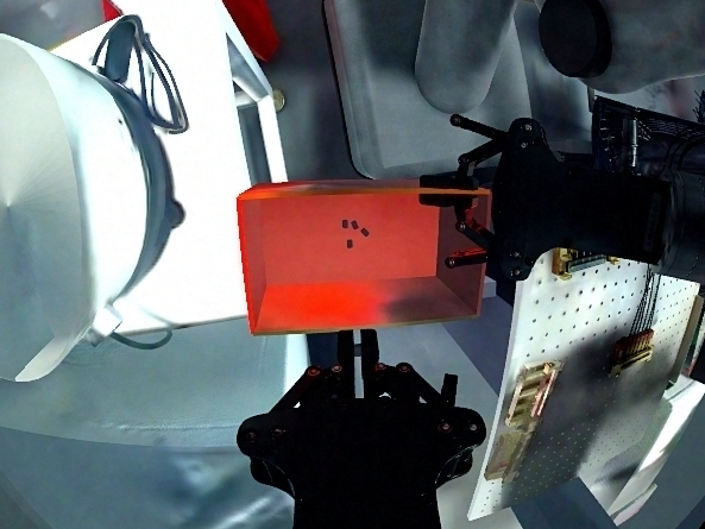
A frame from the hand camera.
At what distance from the camera does pixel [208, 146] appear?
~29.1 centimeters.
Tell me the distance between the camera and the dark looped cable near [115, 51].
~22.6 centimeters.
How far is pixel [93, 307] from pixel [237, 169]?
~17.9 centimeters.
Determine the distance from the dark looped cable near [115, 51] to pixel [29, 165].
~13.5 centimeters.
